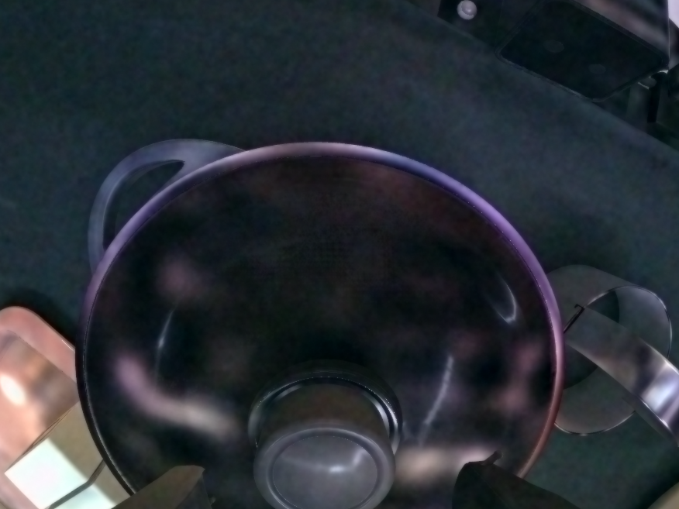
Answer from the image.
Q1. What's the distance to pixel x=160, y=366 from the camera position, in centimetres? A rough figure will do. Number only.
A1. 9

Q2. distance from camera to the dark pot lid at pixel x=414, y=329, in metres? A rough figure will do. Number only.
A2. 0.09

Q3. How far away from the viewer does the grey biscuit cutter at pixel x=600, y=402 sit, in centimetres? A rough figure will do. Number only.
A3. 16

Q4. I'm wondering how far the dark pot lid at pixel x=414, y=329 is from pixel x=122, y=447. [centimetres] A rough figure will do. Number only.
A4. 7

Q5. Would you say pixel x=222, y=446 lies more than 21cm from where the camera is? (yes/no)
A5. No

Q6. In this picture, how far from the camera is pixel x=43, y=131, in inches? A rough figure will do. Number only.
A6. 6

